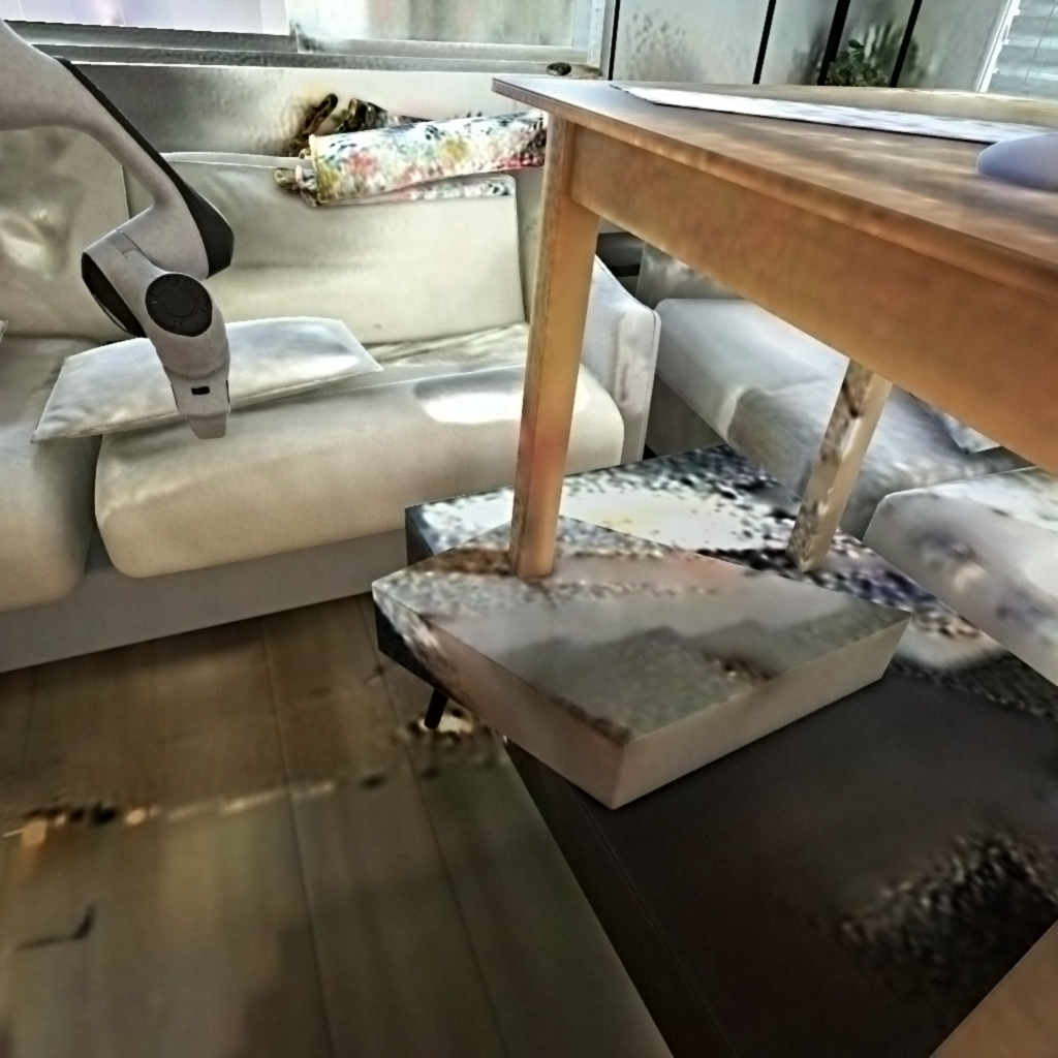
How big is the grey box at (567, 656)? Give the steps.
Real size: about 43.9 cm
Opposite edges: (374, 603), (795, 720)
Apparent size = sqrt((795 - 374)^2 + (720 - 603)^2) = 437 px
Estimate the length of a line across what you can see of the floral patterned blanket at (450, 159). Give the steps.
Real size: about 61.5 cm
Opposite edges: (288, 147), (541, 166)
Apparent size = sqrt((541 - 288)^2 + (166 - 147)^2) = 254 px
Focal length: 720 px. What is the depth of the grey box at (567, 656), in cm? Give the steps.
Distance = focal length * real size / apparent size = 720 * 43.9 / 437 = 72.3 cm
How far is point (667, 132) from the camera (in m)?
0.342
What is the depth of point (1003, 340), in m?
0.242
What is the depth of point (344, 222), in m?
1.555
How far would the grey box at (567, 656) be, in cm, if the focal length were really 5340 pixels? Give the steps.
Distance = focal length * real size / apparent size = 5340 * 43.9 / 437 = 536.4 cm
